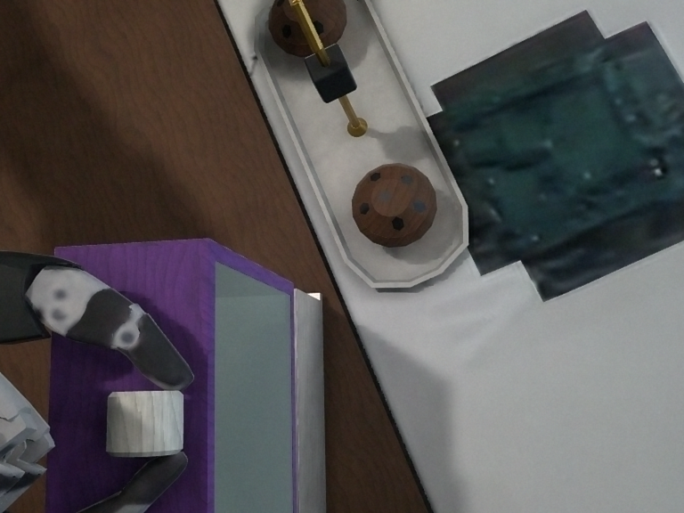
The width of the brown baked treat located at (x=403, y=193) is 4.8 cm.
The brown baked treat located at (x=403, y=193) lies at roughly 42.8 cm from the camera.
